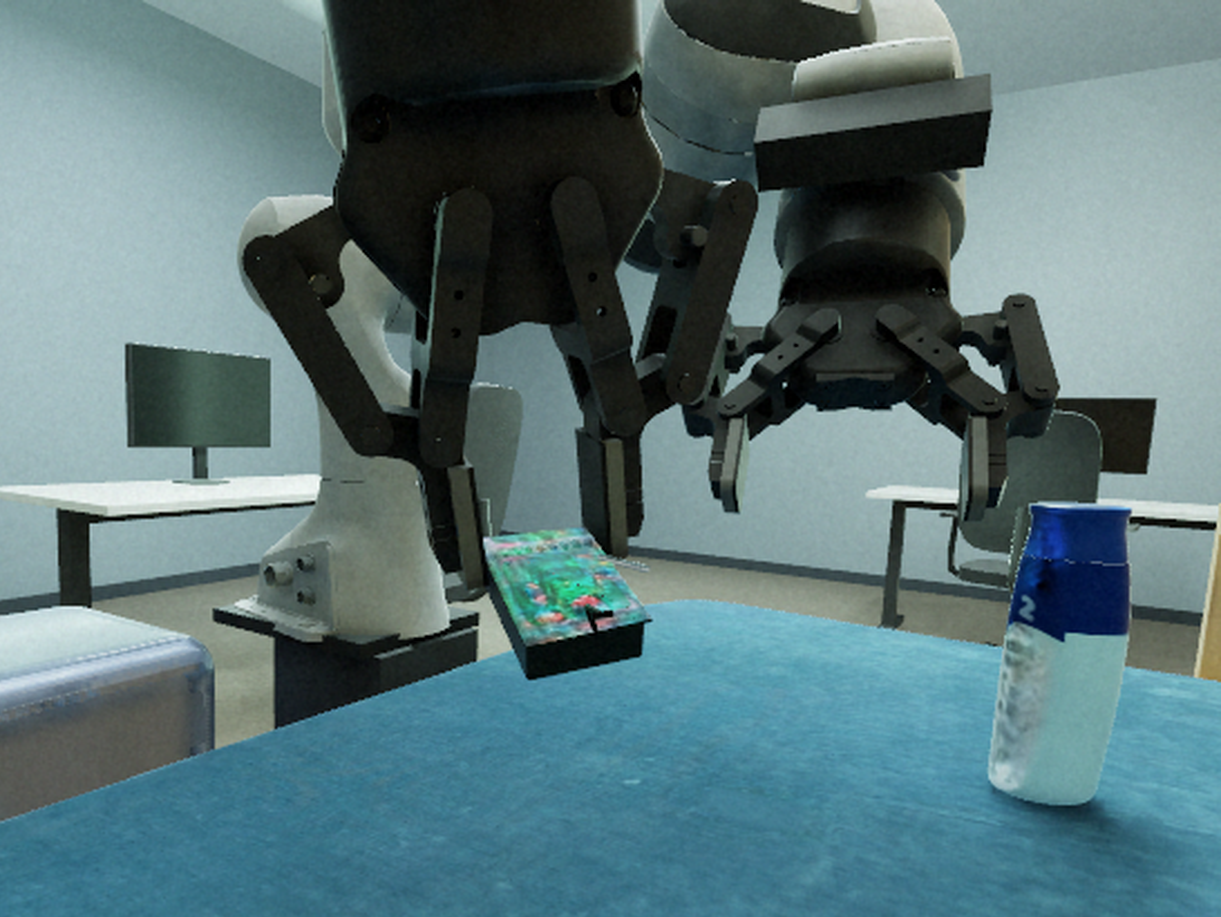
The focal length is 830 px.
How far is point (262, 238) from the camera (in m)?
0.193
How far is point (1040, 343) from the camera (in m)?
0.336
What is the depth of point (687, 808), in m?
0.446
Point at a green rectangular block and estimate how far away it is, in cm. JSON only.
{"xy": [573, 587], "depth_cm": 22.5}
